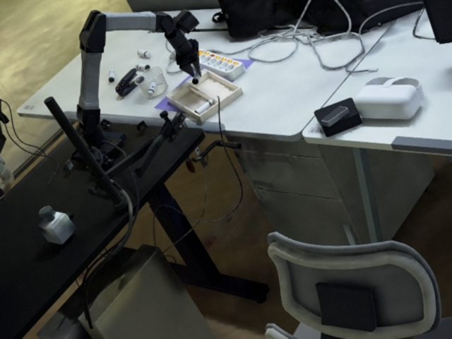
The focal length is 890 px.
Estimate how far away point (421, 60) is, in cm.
277.2
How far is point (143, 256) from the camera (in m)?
3.007
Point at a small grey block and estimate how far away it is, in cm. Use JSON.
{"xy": [332, 119], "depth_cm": 261.3}
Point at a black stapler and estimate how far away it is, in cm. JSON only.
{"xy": [125, 82], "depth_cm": 347.6}
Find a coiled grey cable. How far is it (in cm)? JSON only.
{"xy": [286, 37], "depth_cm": 328.2}
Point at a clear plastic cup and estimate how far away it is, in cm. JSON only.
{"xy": [152, 87], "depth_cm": 334.2}
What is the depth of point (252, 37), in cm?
342.2
